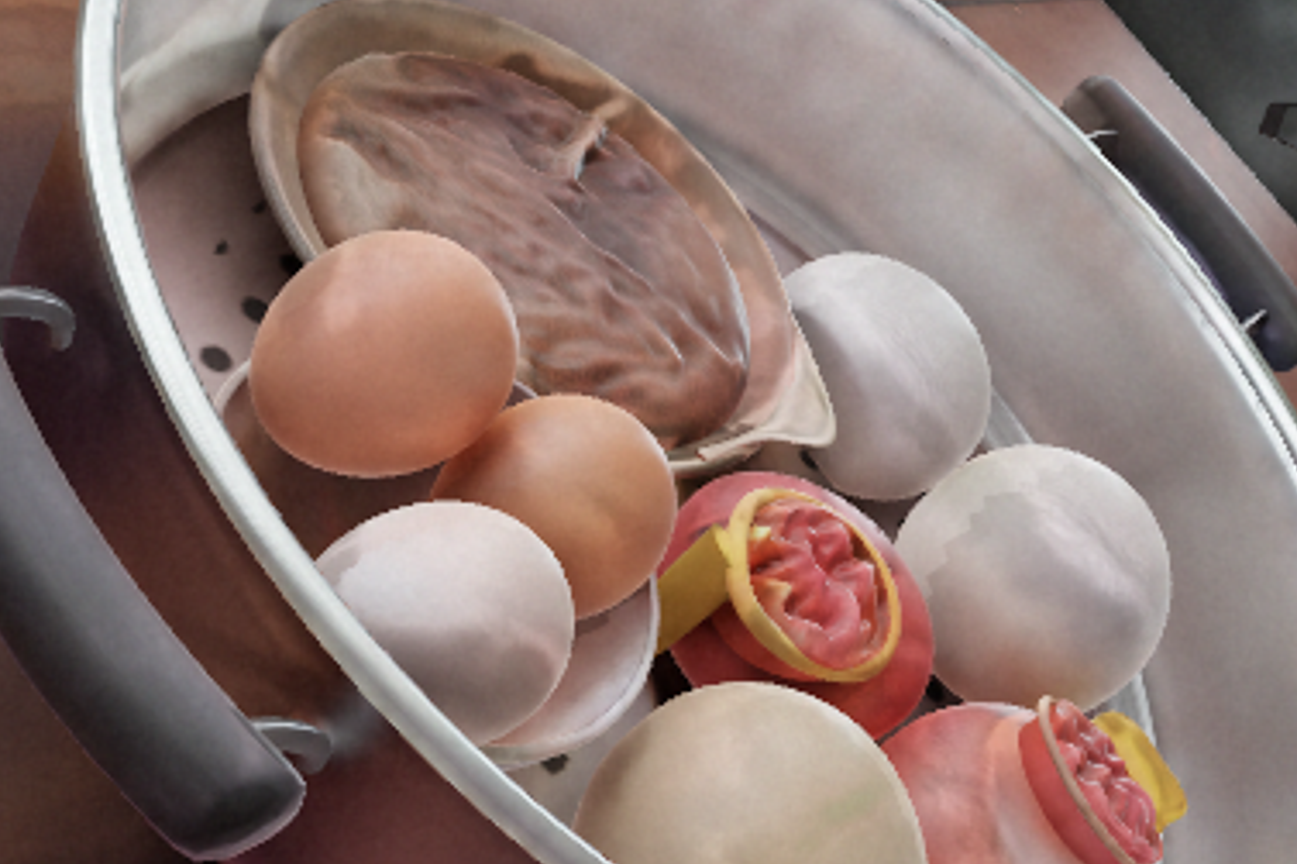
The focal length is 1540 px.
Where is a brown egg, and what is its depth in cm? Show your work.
Position in the image: (424, 318)
Edges: (258, 419), (505, 296)
Size in the image = √((505 - 258)² + (419 - 296)²) = 276 px
Physical size ≈ 5.3 cm
Distance from the camera = focal length × physical size / size in the image = 1540 × 5.3 / 276 = 29.6 cm
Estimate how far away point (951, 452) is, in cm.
45.7
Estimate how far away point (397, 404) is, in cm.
28.8
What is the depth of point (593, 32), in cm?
48.2
